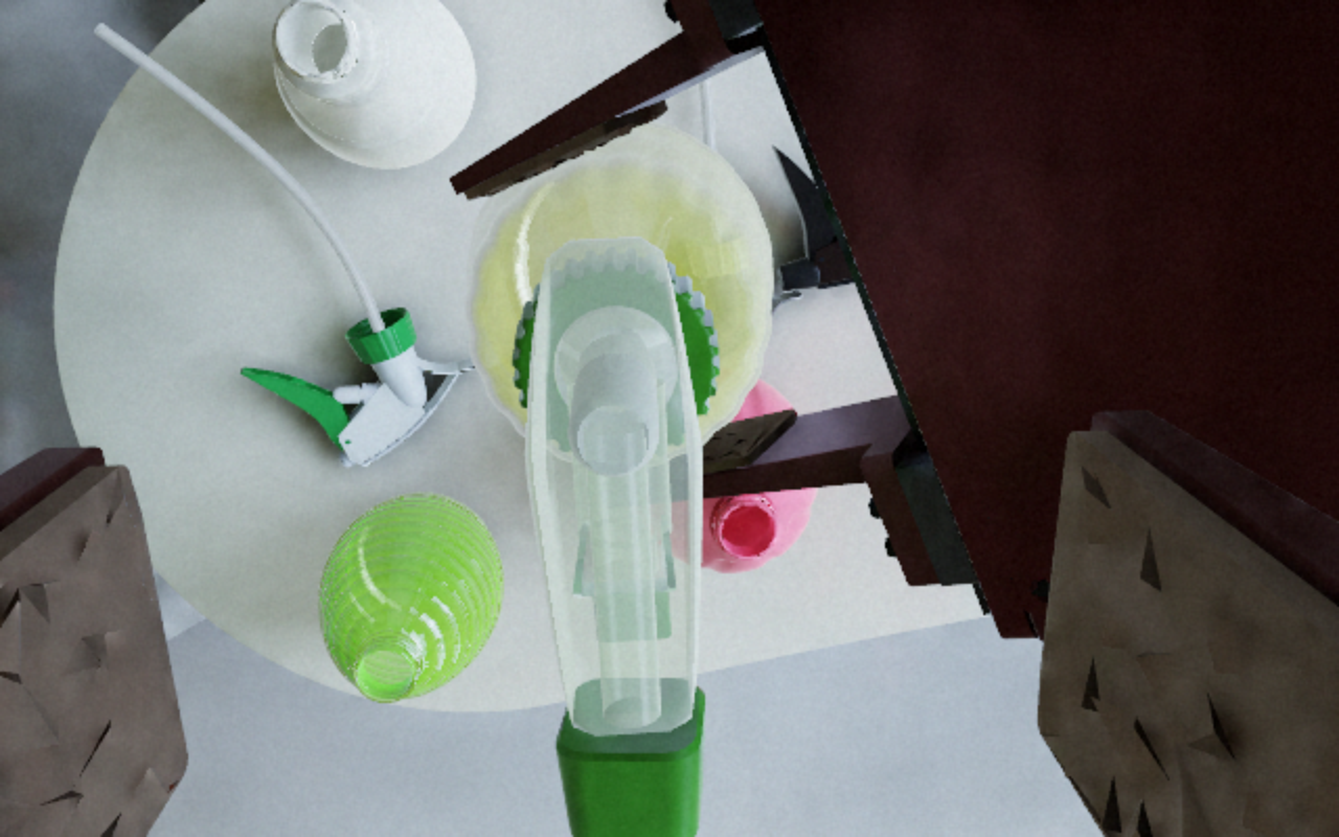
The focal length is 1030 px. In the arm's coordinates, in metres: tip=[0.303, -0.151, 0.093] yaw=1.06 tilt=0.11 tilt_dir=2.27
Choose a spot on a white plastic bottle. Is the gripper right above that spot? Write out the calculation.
White plastic bottle: pixel (402, 53)
Where the gripper would land: (602, 442)
Error right in the image ≈ -0.066 m
Error up in the image ≈ 0.075 m
Image right, in the arm's axes = (cos(yaw), sin(yaw)) = (cos(1.06), sin(1.06)) = (0.489, 0.872)
Image up, in the arm's axes = (-sin(yaw), cos(yaw)) = (-0.872, 0.489)
Move = error right · image right + error up · image up = -0.066 · (0.489, 0.872) + 0.075 · (-0.872, 0.489) = (-0.098, -0.021) m
New position = tip + move = (0.303, -0.151) + (-0.098, -0.021) = (0.205, -0.172) m
Length of the move = √((-0.098)² + (-0.021)²) = 0.100 m
Lined up (within 0.02 m)? 0.100 ≥ 0.02, so no
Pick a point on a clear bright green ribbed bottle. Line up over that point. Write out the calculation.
Clear bright green ribbed bottle: pixel (411, 620)
Where the gripper would land: (602, 442)
Error right in the image ≈ -0.082 m
Error up in the image ≈ -0.147 m
Image right, in the arm's axes = (cos(yaw), sin(yaw)) = (cos(1.06), sin(1.06)) = (0.489, 0.872)
Image up, in the arm's axes = (-sin(yaw), cos(yaw)) = (-0.872, 0.489)
Move = error right · image right + error up · image up = -0.082 · (0.489, 0.872) + (-0.147) · (-0.872, 0.489) = (0.088, -0.143) m
New position = tip + move = (0.303, -0.151) + (0.088, -0.143) = (0.391, -0.294) m
Length of the move = √(0.088² + (-0.143)²) = 0.168 m
Lined up before the move (within 0.02 m)? 0.168 ≥ 0.02, so no
